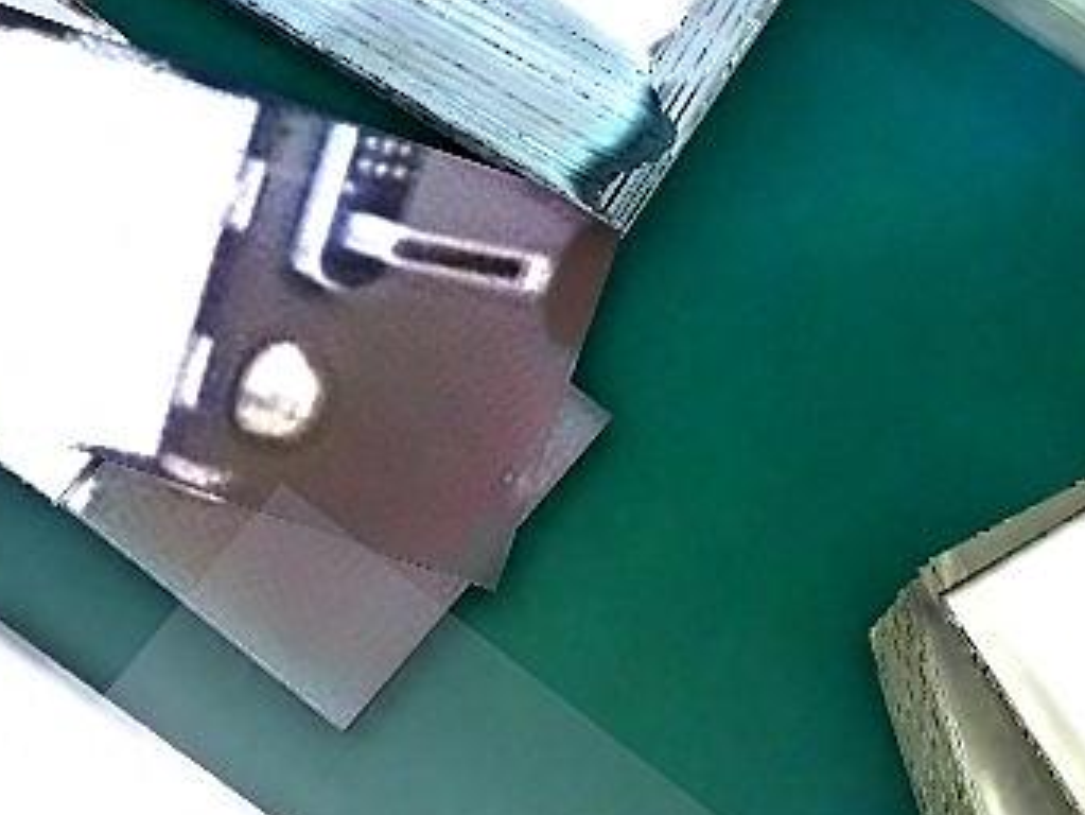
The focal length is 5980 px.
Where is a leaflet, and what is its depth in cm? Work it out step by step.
Location: (58, 170)
Opposite edges: (154, 473), (283, 96)
Size in the image = √((283 − 154)² + (473 − 96)²) = 398 px
Actual size ≈ 11.3 cm
Distance = focal length × actual size / size in the image = 5980 × 11.3 / 398 = 169.8 cm
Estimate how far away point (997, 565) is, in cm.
150.5
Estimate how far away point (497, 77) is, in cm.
157.1
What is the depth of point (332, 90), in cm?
164.9
